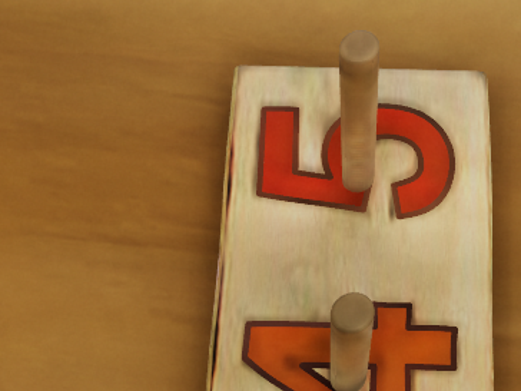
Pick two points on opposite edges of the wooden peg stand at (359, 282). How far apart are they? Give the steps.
Physical span: about 5.5 cm
Edge pixels: (216, 282), (492, 282)
Apparent span = 492 - 216 = 276 px
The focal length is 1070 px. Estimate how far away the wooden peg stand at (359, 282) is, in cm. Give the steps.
Depth = focal length * physical span / apparent span = 1070 * 5.5 / 276 = 21.3 cm
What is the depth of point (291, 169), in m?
0.22
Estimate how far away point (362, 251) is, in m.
0.21
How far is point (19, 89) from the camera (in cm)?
24.1
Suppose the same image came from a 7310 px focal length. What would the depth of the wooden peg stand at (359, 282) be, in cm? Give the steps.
Depth = focal length * physical span / apparent span = 7310 * 5.5 / 276 = 145.7 cm
